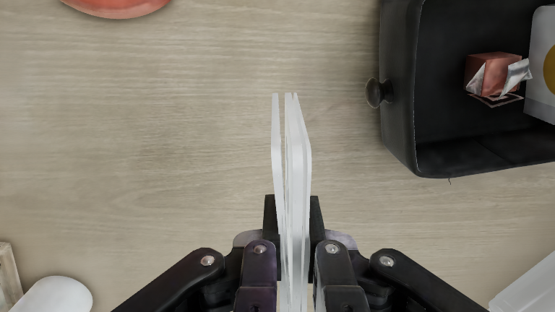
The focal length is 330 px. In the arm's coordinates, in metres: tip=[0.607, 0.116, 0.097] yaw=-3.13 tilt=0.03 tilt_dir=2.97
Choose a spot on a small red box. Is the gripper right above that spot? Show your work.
Small red box: pixel (487, 69)
Where the gripper would land: (287, 187)
Offset right in the image ≈ 0.161 m
Offset up in the image ≈ 0.050 m
Image right, in the arm's axes = (cos(yaw), sin(yaw)) = (cos(-3.13), sin(-3.13)) = (-1.000, -0.012)
Image up, in the arm's axes = (-sin(yaw), cos(yaw)) = (0.012, -1.000)
Move = offset right · image right + offset up · image up = 0.161 · (-1.000, -0.012) + 0.050 · (0.012, -1.000) = (-0.160, -0.052) m
Goal = tip + move = (0.607, 0.116) + (-0.160, -0.052) = (0.447, 0.064) m
Length of the move = √((-0.160)² + (-0.052)²) = 0.168 m
Lined up (within 0.02 m)? 0.168 ≥ 0.02, so no
